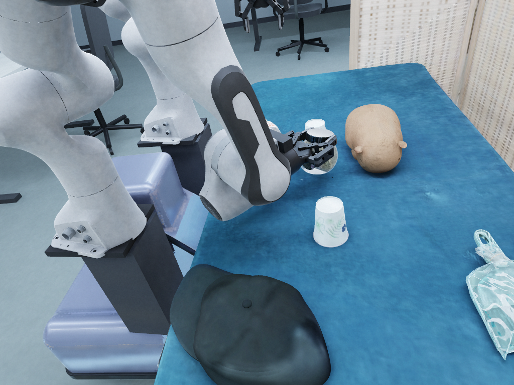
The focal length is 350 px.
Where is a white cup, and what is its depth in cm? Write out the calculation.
Position in the image: (326, 232)
Opposite edges: (331, 196), (331, 247)
Apparent size = 247 - 196 = 51 px
True size ≈ 10.2 cm
Distance from the camera = focal length × true size / apparent size = 350 × 10.2 / 51 = 70.0 cm
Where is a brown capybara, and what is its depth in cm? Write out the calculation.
Position in the image: (382, 149)
Opposite edges: (349, 146), (400, 130)
Apparent size = √((400 - 349)² + (146 - 130)²) = 53 px
True size ≈ 13.0 cm
Distance from the camera = focal length × true size / apparent size = 350 × 13.0 / 53 = 85.8 cm
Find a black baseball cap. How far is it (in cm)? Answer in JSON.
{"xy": [271, 327], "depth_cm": 48.6}
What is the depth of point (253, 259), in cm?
71.2
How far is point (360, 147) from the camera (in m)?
0.843
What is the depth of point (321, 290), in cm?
62.9
